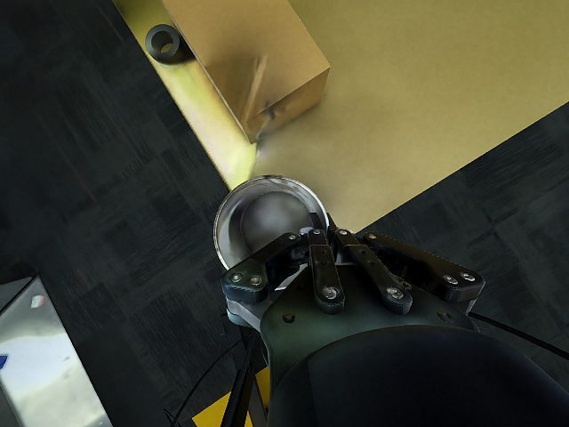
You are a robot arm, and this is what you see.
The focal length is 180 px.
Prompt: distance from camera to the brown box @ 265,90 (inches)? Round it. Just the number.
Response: 8

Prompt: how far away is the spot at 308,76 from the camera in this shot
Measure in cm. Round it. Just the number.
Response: 21

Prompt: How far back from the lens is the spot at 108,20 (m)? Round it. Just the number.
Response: 0.97

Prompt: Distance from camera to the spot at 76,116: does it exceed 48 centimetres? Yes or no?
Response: yes

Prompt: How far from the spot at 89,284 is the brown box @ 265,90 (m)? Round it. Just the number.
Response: 1.36

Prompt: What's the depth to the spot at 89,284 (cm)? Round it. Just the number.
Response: 95

